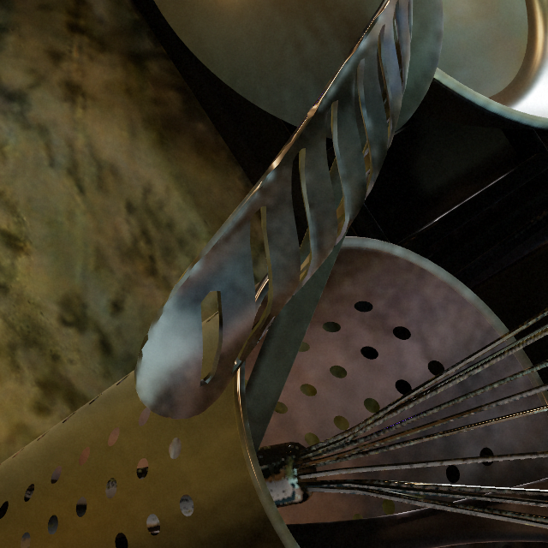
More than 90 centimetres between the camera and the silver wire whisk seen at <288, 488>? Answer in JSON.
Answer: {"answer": false}
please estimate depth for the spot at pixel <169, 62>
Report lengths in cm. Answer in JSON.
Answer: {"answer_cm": 72.4}
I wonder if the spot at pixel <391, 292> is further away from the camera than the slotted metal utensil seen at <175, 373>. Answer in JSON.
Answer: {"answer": true}
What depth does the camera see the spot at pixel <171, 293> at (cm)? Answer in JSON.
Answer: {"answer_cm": 32.8}
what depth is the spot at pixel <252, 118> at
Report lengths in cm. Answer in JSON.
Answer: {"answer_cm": 72.9}
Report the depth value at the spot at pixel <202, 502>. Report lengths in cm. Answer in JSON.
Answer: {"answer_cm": 42.2}
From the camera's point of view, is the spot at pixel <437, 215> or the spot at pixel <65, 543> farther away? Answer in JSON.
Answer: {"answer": "spot at pixel <437, 215>"}
